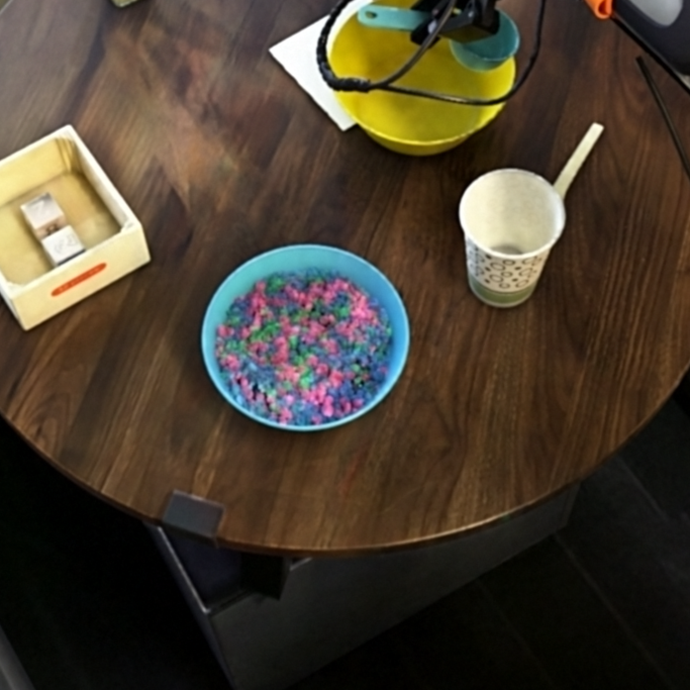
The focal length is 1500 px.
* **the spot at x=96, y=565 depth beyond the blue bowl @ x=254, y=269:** 1.04 m
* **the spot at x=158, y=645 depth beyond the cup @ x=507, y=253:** 0.92 m
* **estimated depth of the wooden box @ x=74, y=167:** 1.41 m
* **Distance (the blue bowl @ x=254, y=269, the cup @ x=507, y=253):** 0.24 m
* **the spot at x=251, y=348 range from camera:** 1.29 m
